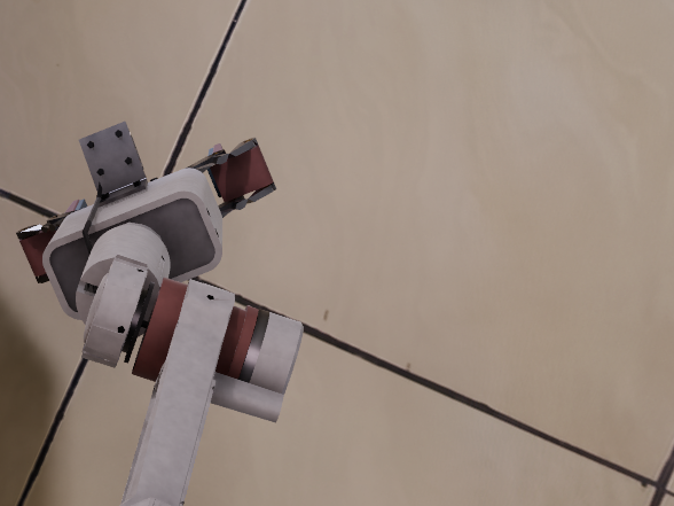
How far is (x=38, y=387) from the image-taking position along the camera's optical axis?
164.1 centimetres

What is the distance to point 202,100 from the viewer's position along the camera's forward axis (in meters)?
1.64

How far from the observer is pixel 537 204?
5.211 ft

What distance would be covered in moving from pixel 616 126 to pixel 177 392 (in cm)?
65.5

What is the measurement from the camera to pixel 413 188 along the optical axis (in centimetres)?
160.4

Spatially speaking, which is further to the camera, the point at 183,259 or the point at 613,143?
the point at 613,143

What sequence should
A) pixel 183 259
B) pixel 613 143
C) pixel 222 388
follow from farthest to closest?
pixel 613 143 → pixel 183 259 → pixel 222 388

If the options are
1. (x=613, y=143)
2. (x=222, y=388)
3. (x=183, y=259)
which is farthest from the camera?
(x=613, y=143)

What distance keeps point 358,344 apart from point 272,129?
0.16 meters

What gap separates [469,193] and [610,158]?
99mm

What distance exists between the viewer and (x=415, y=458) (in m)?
1.59

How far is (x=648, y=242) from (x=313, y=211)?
0.760ft

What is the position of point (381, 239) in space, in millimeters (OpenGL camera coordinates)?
(30, 9, -1606)

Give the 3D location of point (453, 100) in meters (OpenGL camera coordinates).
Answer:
(0.080, 0.105, -1.604)

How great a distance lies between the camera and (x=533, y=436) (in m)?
1.58

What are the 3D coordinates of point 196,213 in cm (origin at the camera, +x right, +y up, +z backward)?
(-7.1, 2.0, -117.7)

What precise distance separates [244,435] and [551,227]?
10.05 inches

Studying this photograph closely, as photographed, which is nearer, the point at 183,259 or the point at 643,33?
the point at 183,259

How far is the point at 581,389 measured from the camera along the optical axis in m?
1.57

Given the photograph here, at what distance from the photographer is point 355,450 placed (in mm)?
1598

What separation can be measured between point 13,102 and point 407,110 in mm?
282

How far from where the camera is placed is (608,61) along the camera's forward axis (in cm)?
158.7
